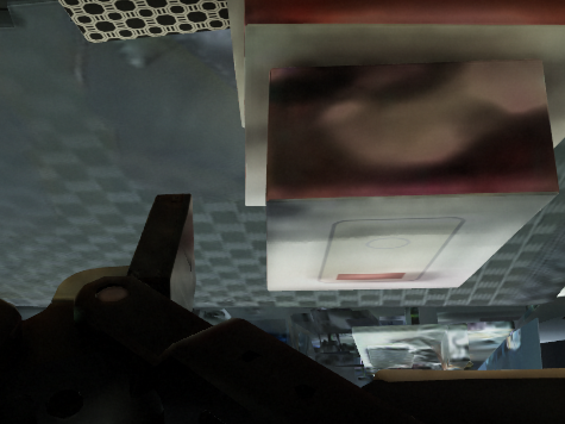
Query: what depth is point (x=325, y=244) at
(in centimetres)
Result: 14.9
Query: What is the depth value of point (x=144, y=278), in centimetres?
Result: 12.1
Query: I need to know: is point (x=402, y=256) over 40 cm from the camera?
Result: No.
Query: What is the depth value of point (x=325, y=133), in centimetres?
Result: 12.7
